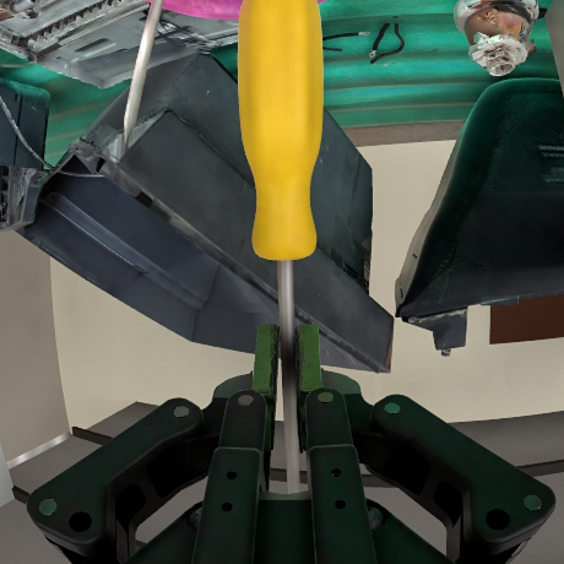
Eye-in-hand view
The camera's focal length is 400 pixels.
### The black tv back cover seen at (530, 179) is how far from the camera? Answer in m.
about 0.407 m

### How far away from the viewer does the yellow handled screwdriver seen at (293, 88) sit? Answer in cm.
about 11.5 cm

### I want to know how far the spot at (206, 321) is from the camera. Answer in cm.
about 83.4 cm

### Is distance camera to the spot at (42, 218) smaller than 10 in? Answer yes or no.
no

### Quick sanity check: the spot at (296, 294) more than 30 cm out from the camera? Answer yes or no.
yes

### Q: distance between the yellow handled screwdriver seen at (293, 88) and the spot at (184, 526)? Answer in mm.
about 126 mm

